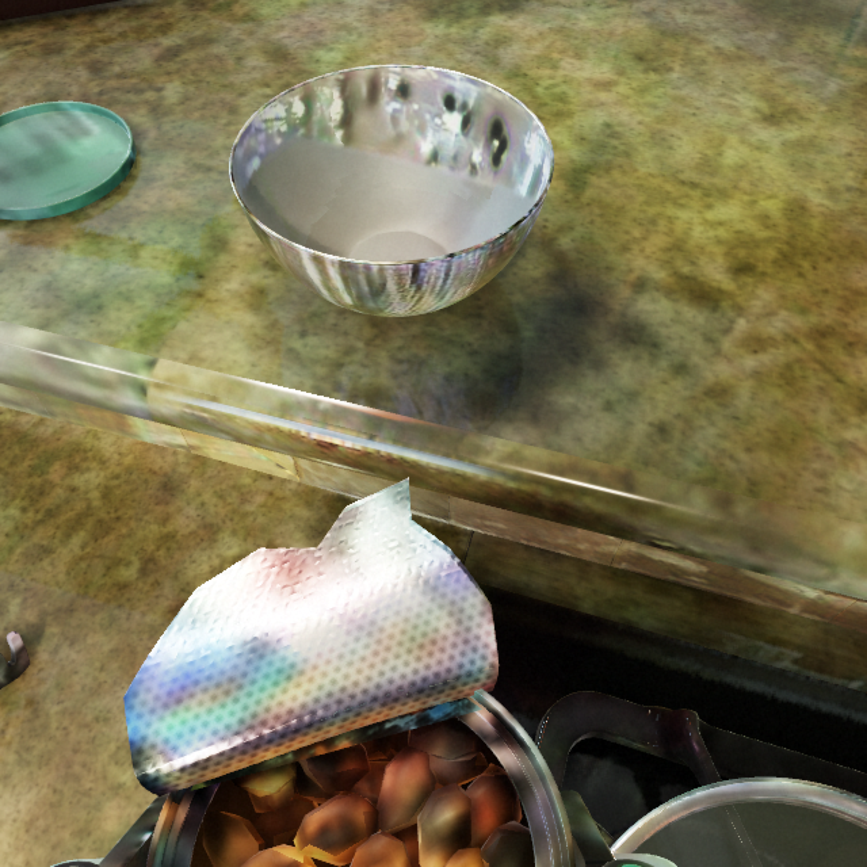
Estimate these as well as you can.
What two moves in the plane at right angles to the fingers would put the TCP in line with the steel mixing bowl at column 451, row 212 in cm? Answer in a sentence.
I'd say 2.2 centimetres right and 20.5 centimetres up.
What depth does the camera see the steel mixing bowl at column 451, row 212 at in cm? Tell me briefly.
Around 33.7 centimetres.
Along the gripper's forward direction, how far do the fingertips have left to the green lid at column 94, row 146 in cm? Tell me briefly.
The green lid at column 94, row 146: 16.9 centimetres.
